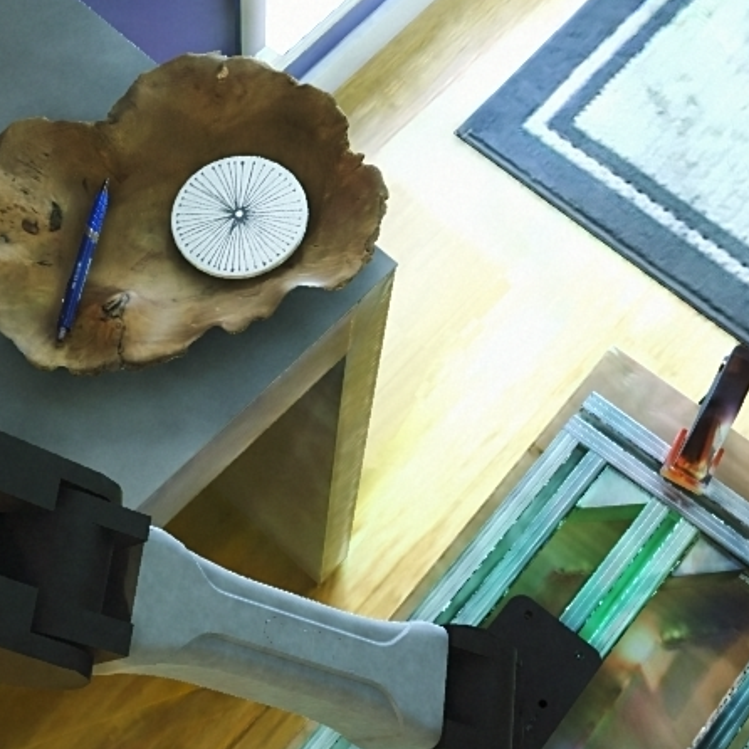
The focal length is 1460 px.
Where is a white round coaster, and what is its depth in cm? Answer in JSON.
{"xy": [222, 209], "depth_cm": 111.0}
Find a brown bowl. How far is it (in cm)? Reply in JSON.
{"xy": [34, 204], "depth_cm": 109.2}
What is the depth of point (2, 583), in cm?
61.2
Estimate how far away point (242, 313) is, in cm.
105.5
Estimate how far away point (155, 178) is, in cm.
112.7
